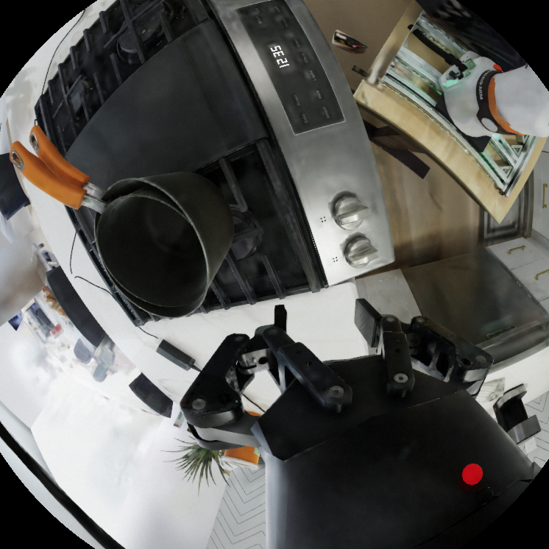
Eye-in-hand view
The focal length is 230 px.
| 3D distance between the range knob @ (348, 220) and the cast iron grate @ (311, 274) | 4.2in |
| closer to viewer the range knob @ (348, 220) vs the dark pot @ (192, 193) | The dark pot |
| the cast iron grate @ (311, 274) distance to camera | 14.2in |
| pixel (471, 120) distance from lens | 9.6in |
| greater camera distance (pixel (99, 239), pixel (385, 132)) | Pixel (385, 132) |
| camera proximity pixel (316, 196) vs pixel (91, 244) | Pixel (316, 196) |
